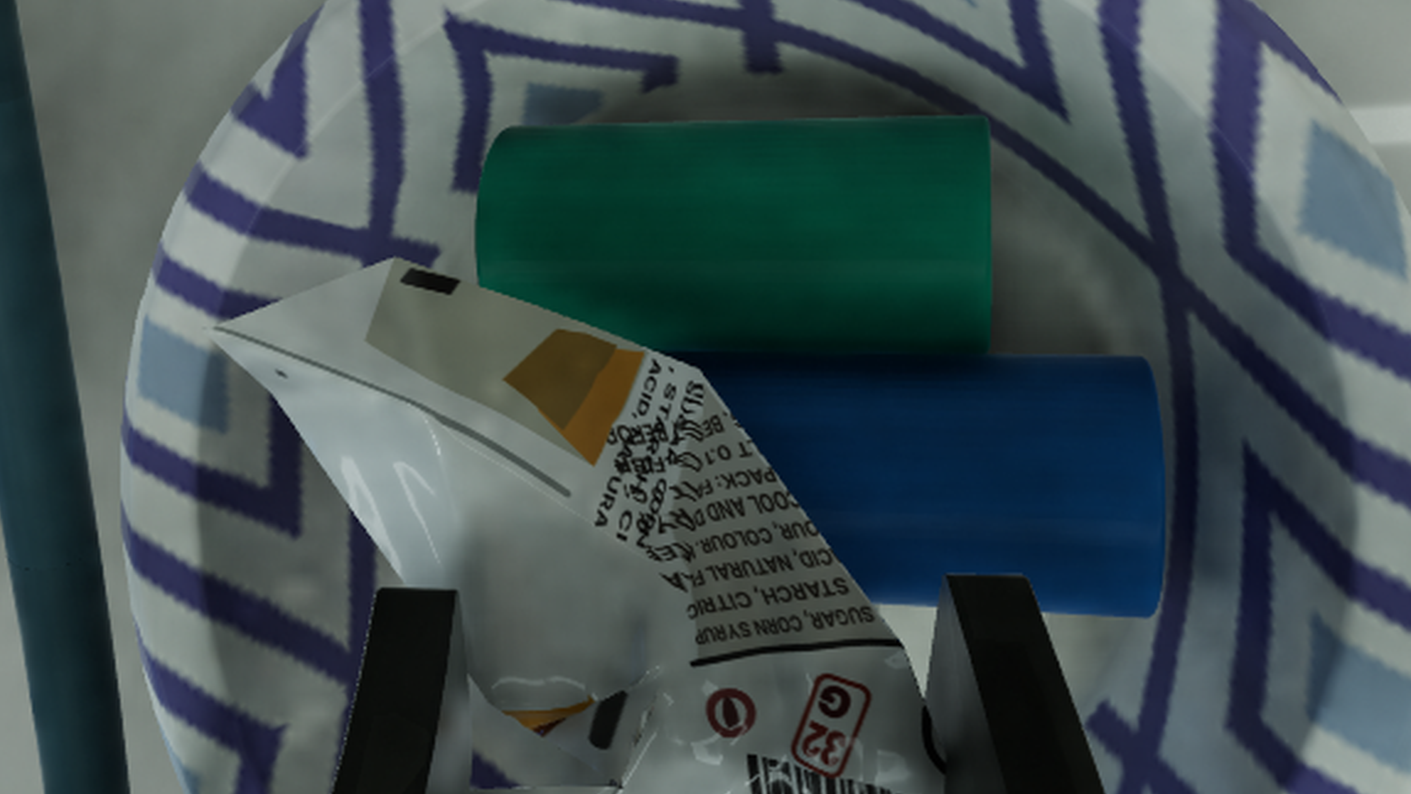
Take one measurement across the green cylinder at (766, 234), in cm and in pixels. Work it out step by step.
Real span ≈ 5.9 cm
Edge pixels: (474, 234), (993, 234)
Span in the image = 993 - 474 = 519 px
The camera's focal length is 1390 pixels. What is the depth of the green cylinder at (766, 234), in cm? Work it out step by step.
Distance from the camera = focal length · real span / span in the image = 1390 · 5.9 / 519 = 15.8 cm
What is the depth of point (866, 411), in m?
0.155
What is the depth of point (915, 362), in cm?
16.1
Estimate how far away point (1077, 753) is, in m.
0.106
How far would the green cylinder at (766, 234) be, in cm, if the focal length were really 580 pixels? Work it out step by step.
Distance from the camera = focal length · real span / span in the image = 580 · 5.9 / 519 = 6.6 cm
